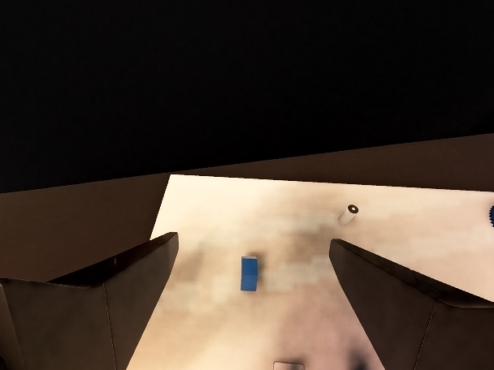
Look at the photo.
Suppose you drive the end effector forward by 2.3 centimetres. Would you still come up short of the small blue block @ (x=251, y=279)? Answer yes or no.
No
how should u move the fingers to reach the spot at (x=191, y=282) (side, height, depth)
Left by 4.0 centimetres; down by 4.3 centimetres; forward by 2.4 centimetres
How far would my fingertips travel in a straight line to get to the spot at (x=381, y=207)?
13.7 centimetres
left or right for the spot at (x=52, y=225)
Left
For this frame, decide whether the end effector is aligned with the small blue block @ (x=251, y=279) to within 5 centimetres. Answer yes or no.
Yes
